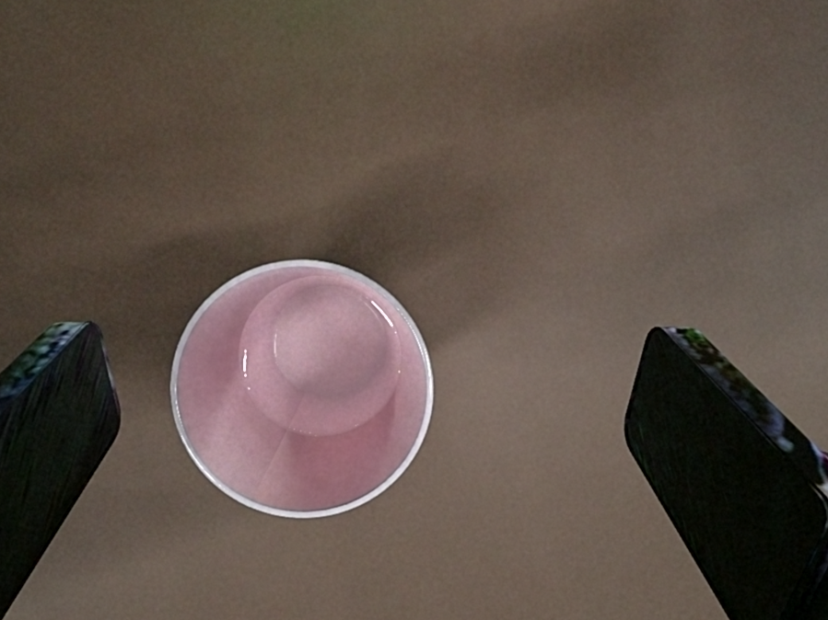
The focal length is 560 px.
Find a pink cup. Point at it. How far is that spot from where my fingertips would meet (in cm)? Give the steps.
Where the fingertips would meet: at (370, 331), depth ≈ 10.4 cm
Pink cup: at (280, 430), depth ≈ 20.9 cm
Ahead = object depth − fingertip depth = 20.9 − 10.4 = 10.5 cm
Right of the fingertips ≈ -3.7 cm
Down from the fingertips ≈ 4.6 cm
Total distance = √(ahead² + right² + down²) = √(10.5² + (-3.7)² + 4.6²) = 12.0 cm
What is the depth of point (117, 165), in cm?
24.1
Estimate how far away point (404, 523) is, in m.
0.253
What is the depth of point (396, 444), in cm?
17.8
